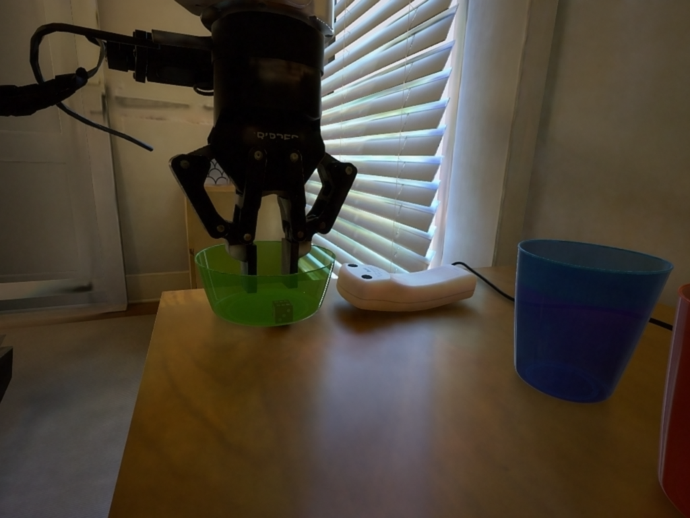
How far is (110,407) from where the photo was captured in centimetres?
137.1

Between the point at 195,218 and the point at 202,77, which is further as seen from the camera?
the point at 195,218

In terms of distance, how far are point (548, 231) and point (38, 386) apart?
1.816 m

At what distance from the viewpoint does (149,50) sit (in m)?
0.286

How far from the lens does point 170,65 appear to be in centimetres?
29.4

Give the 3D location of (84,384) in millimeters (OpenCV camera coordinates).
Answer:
(-1014, 489, 1498)

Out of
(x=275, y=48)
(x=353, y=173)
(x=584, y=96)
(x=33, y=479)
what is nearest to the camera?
(x=275, y=48)

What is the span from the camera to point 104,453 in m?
1.164

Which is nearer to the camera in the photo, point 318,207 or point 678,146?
point 318,207

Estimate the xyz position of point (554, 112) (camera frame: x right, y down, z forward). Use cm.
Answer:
(28.7, -20.0, 52.6)

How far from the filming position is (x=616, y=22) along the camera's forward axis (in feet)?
1.459

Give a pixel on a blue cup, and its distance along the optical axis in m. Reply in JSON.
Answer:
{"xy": [575, 343], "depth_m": 0.207}

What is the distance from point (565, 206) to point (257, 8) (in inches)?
18.19

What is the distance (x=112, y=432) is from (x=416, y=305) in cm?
132.9

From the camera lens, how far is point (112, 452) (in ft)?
3.841

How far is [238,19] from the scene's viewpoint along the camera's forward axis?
229 millimetres

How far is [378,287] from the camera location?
1.053ft

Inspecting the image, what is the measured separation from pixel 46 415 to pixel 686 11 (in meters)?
1.831
